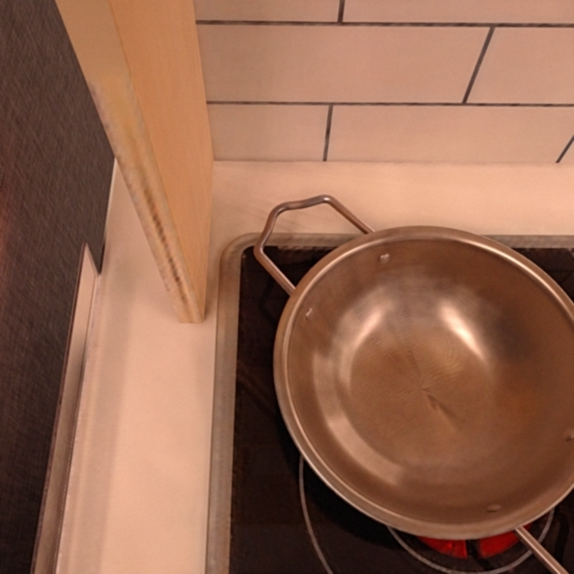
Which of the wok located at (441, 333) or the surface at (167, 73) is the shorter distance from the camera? The surface at (167, 73)
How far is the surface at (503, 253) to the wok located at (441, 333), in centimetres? ~3.7 centimetres
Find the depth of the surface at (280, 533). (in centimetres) ~20.5 centimetres
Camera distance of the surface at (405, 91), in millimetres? ~233 millimetres
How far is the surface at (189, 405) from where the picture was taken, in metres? ~0.226 metres
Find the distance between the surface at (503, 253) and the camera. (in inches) ~8.5 inches
